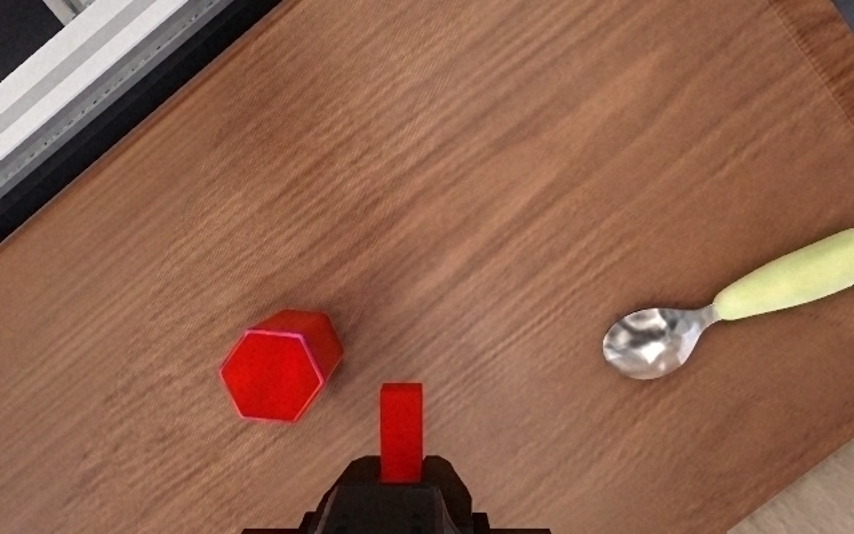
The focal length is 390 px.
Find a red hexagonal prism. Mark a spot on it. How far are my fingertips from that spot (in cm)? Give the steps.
Where the fingertips would meet: at (403, 475), depth ≈ 16.6 cm
Red hexagonal prism: at (298, 345), depth ≈ 15.1 cm
Forward = object depth - fingertip depth = 15.1 - 16.6 = -1.5 cm
Right of the fingertips ≈ -3.9 cm
Down from the fingertips ≈ -5.8 cm
Straight-line distance = √(forward² + right² + down²) = √((-1.5)² + (-3.9)² + (-5.8)²) = 7.1 cm
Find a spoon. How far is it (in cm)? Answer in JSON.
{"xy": [806, 277], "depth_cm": 17.9}
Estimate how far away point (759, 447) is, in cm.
20.0
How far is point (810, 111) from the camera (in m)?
0.187
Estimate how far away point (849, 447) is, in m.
0.199
